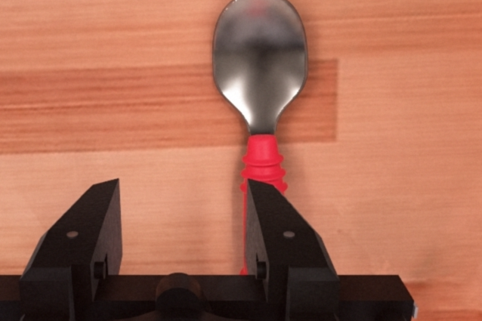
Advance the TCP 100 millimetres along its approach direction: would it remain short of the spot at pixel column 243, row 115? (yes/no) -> No
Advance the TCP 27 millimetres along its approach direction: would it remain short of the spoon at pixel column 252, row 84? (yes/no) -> Yes
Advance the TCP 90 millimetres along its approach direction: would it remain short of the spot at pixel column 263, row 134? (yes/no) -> No
